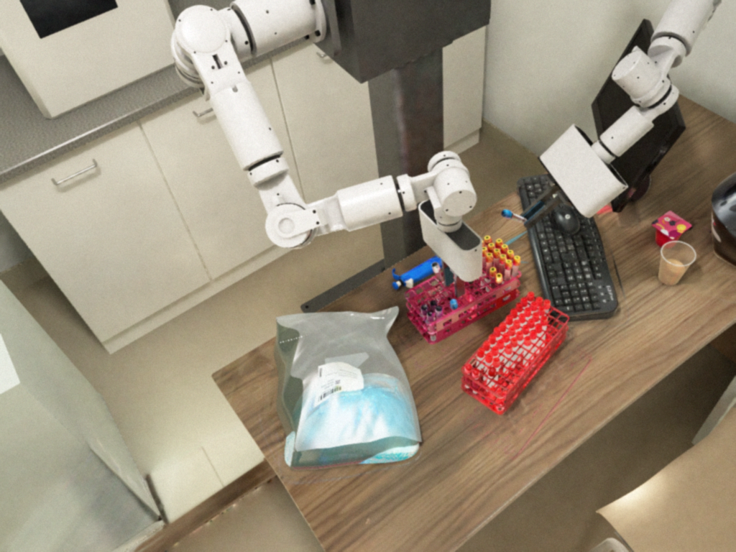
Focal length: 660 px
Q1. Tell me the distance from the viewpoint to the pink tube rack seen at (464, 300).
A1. Approximately 1.48 m

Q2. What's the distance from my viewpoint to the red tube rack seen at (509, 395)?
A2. Approximately 1.28 m

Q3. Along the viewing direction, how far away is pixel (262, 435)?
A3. Approximately 1.34 m

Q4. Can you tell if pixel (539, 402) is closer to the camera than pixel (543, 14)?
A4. Yes

